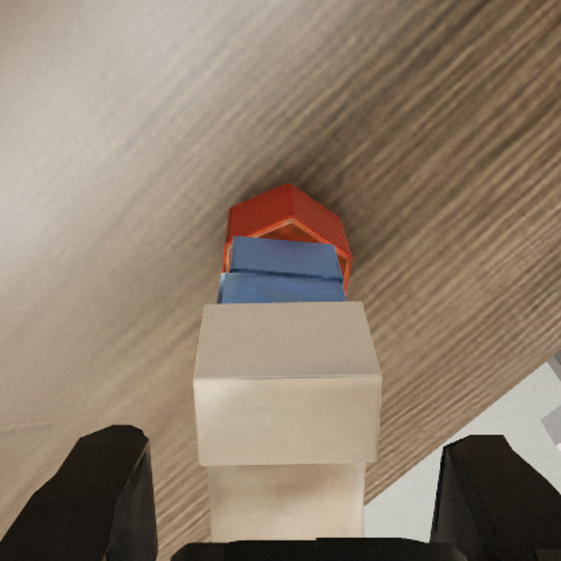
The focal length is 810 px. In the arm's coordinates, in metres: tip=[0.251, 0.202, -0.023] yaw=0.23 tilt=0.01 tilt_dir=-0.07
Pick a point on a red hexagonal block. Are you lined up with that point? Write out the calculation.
Red hexagonal block: at (276, 221)
Spot straight below the gripper: (293, 449)
Gap right in the picture ~ -0.002 m
Gap up in the picture ~ 0.021 m
Picture right, in the arm's axes = (cos(yaw), sin(yaw)) = (cos(0.23), sin(0.23)) = (0.974, 0.228)
Picture up, in the arm's axes = (-sin(yaw), cos(yaw)) = (-0.228, 0.974)
Move = gap right * picture right + gap up * picture up = -0.002 * (0.974, 0.228) + 0.021 * (-0.228, 0.974) = (-0.007, 0.020) m
Goal = tip + move = (0.251, 0.202) + (-0.007, 0.020) = (0.244, 0.222) m
Distance to move = sqrt((-0.007)**2 + 0.020**2) = 0.021 m
Lined up (within 0.02 m)? 0.021 >= 0.02, so no
